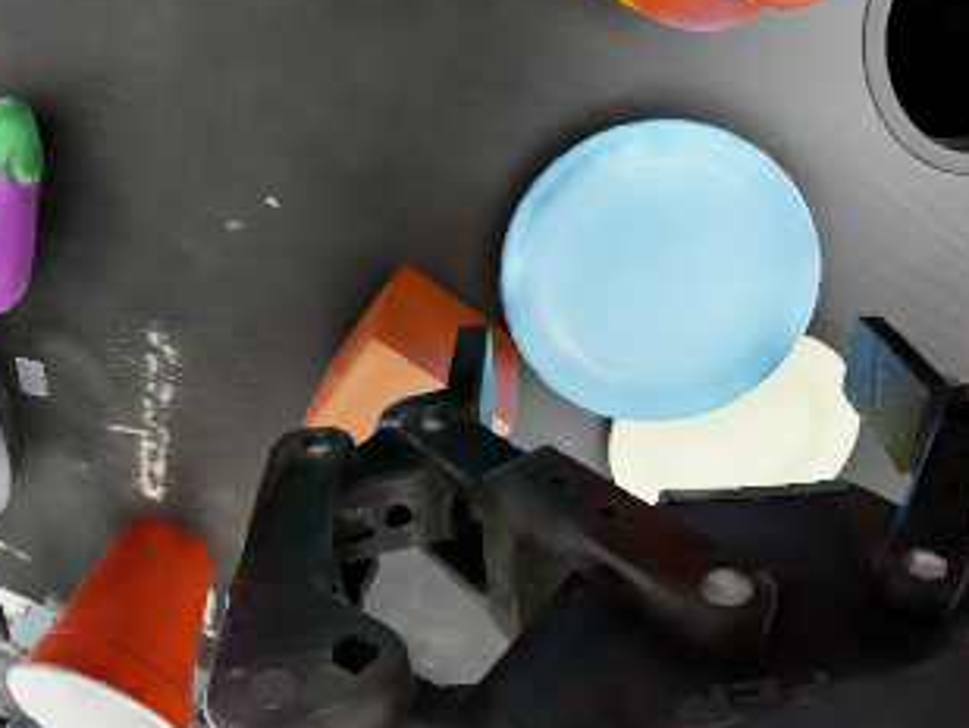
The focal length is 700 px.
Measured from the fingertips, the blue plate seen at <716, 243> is 52 mm away.
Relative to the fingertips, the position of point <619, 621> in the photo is lower.
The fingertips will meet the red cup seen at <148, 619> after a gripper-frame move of 186 mm left, 121 mm down and 6 mm forward.
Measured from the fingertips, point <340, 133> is 112 mm away.
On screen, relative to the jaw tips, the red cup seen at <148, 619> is lower.
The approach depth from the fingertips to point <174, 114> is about 49 mm.
